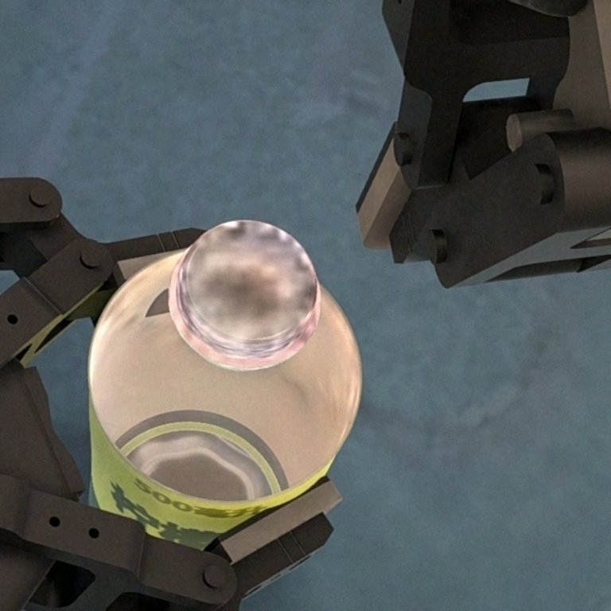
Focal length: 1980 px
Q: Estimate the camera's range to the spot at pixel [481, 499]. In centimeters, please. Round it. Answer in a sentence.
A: The distance between the lens and the spot at pixel [481, 499] is 62 cm.
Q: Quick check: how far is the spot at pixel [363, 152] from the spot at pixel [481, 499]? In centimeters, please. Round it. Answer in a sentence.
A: The vector from the spot at pixel [363, 152] to the spot at pixel [481, 499] has a length of 12 cm.
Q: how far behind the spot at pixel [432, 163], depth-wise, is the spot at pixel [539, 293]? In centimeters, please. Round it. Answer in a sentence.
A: Taking the spot at pixel [432, 163] as the reference, the spot at pixel [539, 293] is farther away by 37 cm.
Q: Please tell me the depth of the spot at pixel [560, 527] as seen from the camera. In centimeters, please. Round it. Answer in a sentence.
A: The spot at pixel [560, 527] sits 62 cm from the camera.
